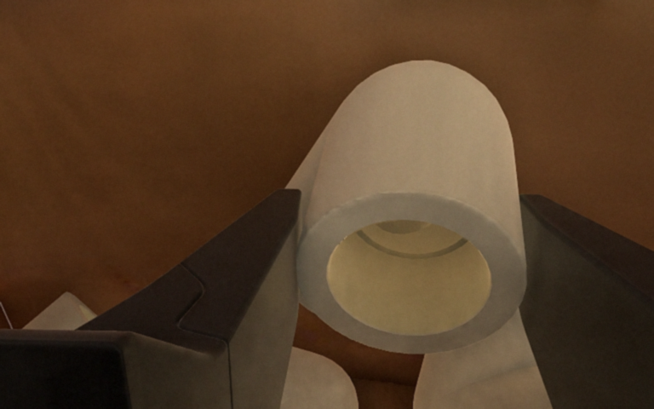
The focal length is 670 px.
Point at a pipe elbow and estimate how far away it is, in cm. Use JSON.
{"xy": [377, 245], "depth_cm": 11.5}
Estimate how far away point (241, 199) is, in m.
0.161
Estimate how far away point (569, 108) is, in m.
0.149
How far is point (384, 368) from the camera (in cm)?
19.9
